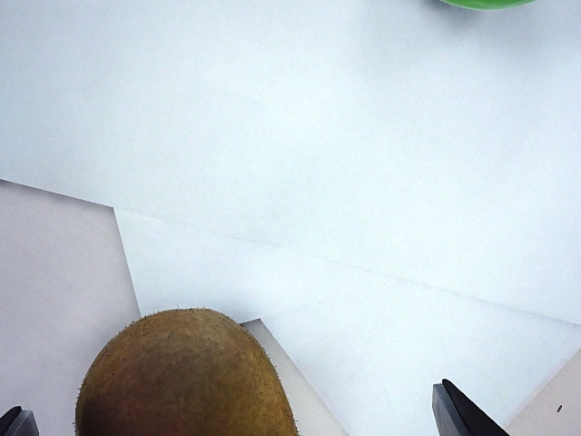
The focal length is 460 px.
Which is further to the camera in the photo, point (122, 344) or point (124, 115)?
point (124, 115)

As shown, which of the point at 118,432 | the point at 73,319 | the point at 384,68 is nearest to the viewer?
the point at 118,432

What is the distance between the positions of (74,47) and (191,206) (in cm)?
6.6

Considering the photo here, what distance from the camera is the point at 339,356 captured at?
0.169 meters

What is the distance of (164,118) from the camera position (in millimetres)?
162

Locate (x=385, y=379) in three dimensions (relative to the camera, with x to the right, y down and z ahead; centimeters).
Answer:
(3.5, 6.0, 17.1)

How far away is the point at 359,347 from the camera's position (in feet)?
0.558

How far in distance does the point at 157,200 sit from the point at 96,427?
2.94 inches

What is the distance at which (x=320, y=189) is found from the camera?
17.0 cm

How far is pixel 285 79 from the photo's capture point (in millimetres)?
170

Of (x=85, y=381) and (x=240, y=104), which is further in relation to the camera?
(x=240, y=104)

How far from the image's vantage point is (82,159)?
0.156 metres

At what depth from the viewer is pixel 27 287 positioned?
0.152 metres

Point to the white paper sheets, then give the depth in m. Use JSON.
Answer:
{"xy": [169, 169], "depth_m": 0.161}

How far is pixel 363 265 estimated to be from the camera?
171 mm

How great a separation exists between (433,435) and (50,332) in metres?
0.141

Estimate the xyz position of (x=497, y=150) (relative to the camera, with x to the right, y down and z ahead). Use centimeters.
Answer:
(8.3, -2.7, 18.5)

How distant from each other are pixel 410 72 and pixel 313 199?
64mm
